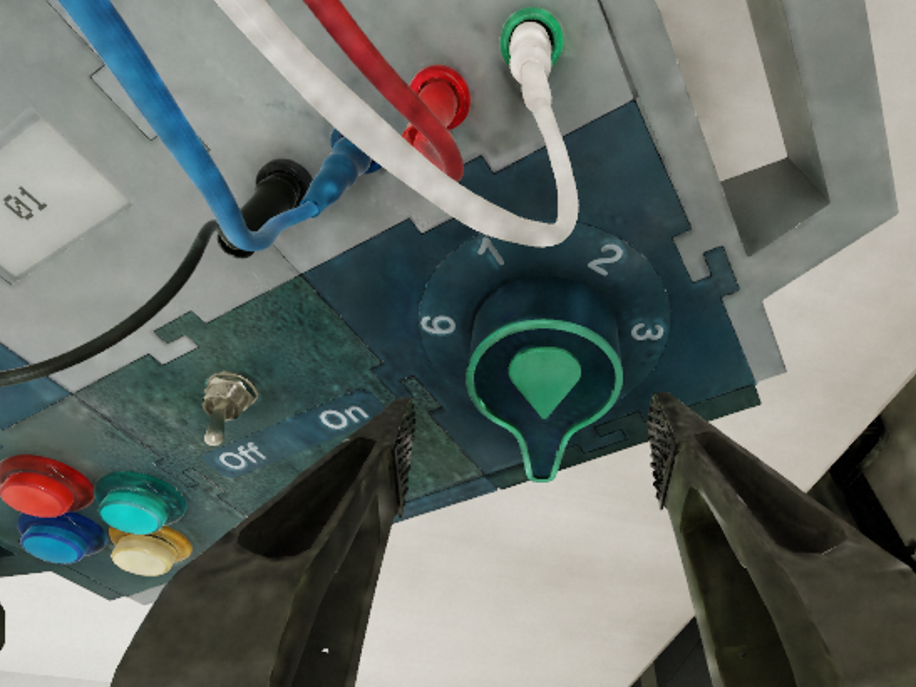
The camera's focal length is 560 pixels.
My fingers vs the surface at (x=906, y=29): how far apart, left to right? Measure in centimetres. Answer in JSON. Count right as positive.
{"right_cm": 13.3}
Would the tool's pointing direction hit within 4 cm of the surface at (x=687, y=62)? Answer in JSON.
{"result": false}
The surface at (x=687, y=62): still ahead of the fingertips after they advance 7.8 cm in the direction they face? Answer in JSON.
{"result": true}
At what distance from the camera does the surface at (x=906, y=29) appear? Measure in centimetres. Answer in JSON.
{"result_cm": 19.6}
